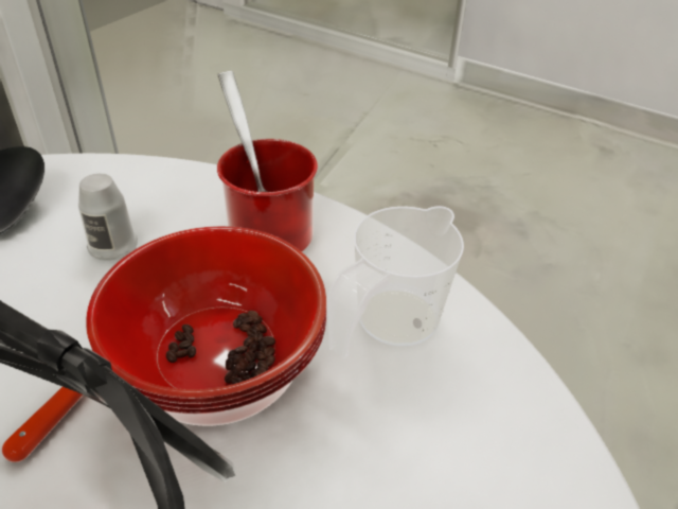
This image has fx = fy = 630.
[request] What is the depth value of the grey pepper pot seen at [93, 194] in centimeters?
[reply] 53.3
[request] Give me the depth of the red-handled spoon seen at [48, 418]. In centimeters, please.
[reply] 43.3
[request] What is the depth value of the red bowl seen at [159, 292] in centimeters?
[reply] 48.9
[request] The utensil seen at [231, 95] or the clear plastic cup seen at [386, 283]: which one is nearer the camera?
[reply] clear plastic cup
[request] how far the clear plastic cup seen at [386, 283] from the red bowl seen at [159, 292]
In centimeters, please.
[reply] 17.7
